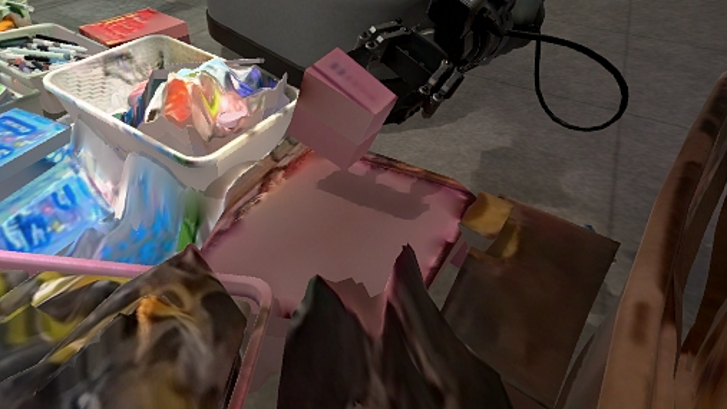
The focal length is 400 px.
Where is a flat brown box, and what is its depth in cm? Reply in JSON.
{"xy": [565, 264], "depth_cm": 33.8}
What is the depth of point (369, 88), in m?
0.311
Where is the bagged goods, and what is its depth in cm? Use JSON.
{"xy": [89, 408], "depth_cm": 20.1}
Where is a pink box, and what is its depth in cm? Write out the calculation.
Position in the image: (323, 121)
Edges: (311, 149), (364, 68)
Size in the image = √((364 - 311)² + (149 - 68)²) = 97 px
Physical size ≈ 8.5 cm
Depth = focal length · physical size / size in the image = 400 · 8.5 / 97 = 35.1 cm
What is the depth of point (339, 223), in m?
0.362
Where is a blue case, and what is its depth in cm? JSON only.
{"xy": [3, 144], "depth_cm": 40.6}
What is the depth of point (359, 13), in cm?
60.2
